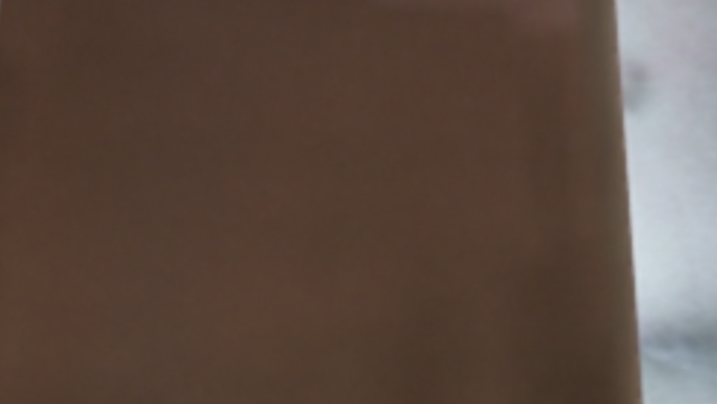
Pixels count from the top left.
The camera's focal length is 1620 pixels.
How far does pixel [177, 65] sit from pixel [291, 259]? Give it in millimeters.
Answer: 18 mm
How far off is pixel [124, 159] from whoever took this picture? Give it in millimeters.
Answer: 122 mm
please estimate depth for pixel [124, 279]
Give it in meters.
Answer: 0.118 m
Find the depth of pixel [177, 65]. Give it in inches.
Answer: 4.9 in
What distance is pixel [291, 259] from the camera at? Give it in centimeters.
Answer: 11.9 cm
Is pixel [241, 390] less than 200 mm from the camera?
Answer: Yes
